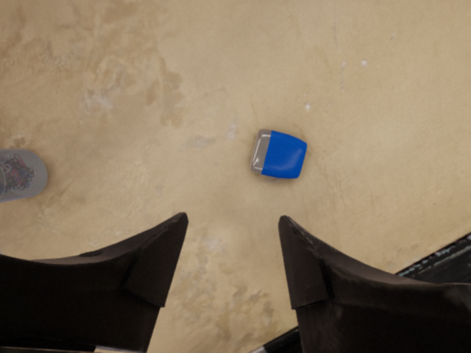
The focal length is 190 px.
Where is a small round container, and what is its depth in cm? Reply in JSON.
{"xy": [30, 174], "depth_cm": 20.9}
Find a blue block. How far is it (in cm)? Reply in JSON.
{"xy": [282, 163], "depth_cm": 19.8}
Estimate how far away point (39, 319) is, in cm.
4.4
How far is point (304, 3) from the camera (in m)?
0.20
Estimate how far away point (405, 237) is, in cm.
22.9
